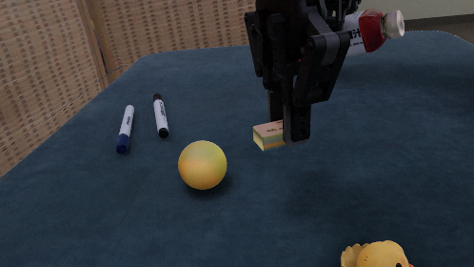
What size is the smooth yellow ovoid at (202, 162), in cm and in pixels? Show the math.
Real size ~ 5.0 cm
Opposite edges: (202, 140), (202, 189)
Apparent size = 189 - 140 = 49 px
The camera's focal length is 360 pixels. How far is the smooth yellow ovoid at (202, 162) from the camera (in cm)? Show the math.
Depth = focal length * real size / apparent size = 360 * 5.0 / 49 = 36.7 cm
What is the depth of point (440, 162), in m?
0.368
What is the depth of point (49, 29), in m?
0.871
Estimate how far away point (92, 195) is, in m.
0.392
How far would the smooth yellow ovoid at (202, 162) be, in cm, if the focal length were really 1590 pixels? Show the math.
Depth = focal length * real size / apparent size = 1590 * 5.0 / 49 = 162.2 cm
